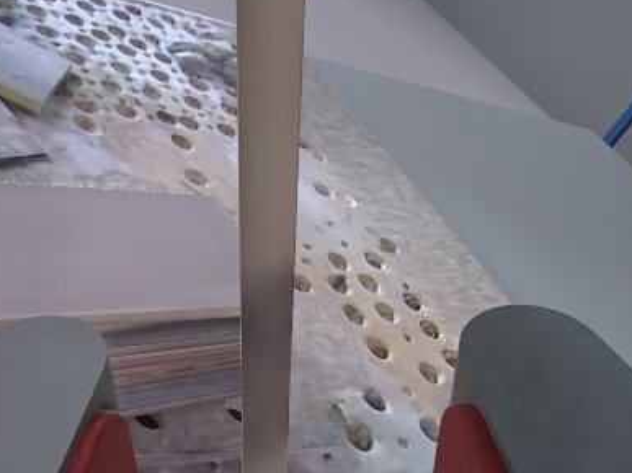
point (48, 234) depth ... 19 inches.
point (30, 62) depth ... 31 inches.
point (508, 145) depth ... 58 inches.
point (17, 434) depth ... 4 inches.
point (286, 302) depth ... 5 inches.
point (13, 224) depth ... 19 inches.
